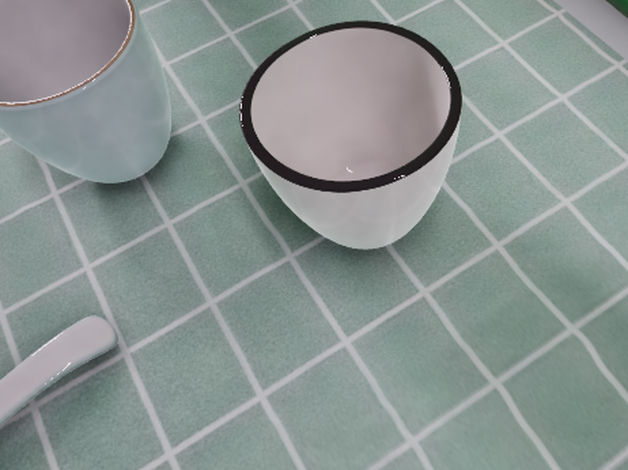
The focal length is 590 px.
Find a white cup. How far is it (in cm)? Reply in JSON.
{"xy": [348, 101], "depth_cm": 24.9}
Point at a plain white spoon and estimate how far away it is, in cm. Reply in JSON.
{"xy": [34, 375], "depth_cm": 22.4}
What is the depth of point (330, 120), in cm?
25.3
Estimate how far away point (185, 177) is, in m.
0.284
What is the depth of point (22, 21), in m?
0.250
